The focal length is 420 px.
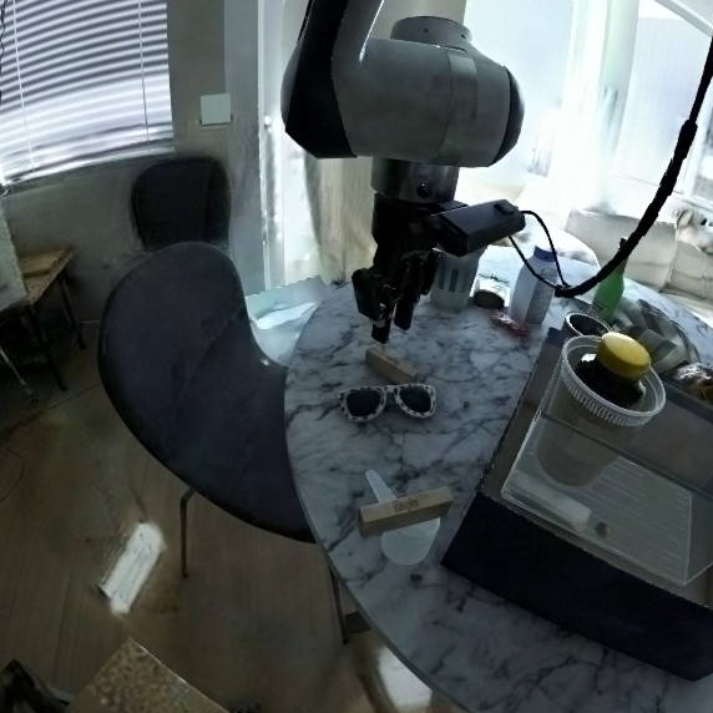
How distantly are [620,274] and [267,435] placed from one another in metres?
0.744

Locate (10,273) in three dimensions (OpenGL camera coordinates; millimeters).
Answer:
(-1190, 309, -1097)

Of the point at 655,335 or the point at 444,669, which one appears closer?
the point at 444,669

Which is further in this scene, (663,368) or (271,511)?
(271,511)

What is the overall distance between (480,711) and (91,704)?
1.059ft

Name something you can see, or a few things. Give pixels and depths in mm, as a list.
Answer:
- wooden block [406,374]: 515 mm
- clear plastic bin [657,483]: 285 mm
- chair [220,400]: 856 mm
- wooden furniture [38,333]: 1311 mm

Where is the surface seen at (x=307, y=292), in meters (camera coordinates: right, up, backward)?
(-0.216, 0.285, -1.844)

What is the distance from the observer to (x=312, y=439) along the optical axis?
0.452 m

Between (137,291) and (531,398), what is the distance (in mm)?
637

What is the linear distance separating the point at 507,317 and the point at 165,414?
63.4cm

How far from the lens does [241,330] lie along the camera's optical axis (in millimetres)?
936

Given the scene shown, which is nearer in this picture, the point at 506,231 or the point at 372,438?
the point at 506,231

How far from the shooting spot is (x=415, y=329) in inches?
25.22

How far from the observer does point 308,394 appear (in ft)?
1.671

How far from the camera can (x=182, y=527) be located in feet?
2.643

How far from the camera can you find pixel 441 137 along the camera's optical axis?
0.261m

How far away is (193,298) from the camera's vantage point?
78.9 centimetres

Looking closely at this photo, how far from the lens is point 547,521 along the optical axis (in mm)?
378
